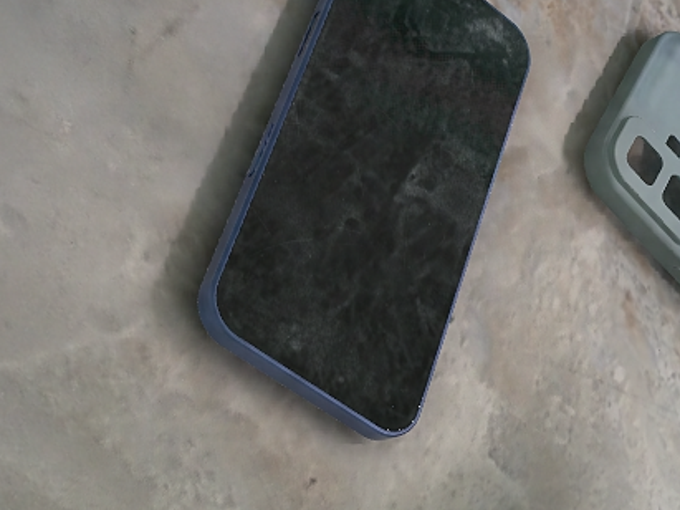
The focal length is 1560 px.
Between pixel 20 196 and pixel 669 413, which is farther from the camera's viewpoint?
pixel 669 413

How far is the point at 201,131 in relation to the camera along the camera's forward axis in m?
0.416

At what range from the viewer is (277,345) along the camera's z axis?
39.9 centimetres

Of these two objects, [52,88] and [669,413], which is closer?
[52,88]

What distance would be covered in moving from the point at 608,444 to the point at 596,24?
14.1cm

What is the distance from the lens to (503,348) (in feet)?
1.506

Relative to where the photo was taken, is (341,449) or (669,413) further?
(669,413)

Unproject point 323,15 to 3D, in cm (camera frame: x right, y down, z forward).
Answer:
(-0.5, -6.7, 43.9)

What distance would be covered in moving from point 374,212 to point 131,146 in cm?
7.1

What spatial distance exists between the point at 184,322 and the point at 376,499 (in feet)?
0.238

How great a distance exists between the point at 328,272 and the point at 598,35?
15.6 centimetres

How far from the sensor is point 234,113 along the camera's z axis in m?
0.424

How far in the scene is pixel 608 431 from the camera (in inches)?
18.70

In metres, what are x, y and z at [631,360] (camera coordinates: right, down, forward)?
(0.091, 0.033, 0.489)

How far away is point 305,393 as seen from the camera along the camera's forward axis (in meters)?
0.405

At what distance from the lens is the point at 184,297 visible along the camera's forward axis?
15.75 inches

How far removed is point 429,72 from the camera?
458 millimetres

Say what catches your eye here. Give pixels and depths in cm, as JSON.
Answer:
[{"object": "phone", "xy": [383, 181], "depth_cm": 43.5}]
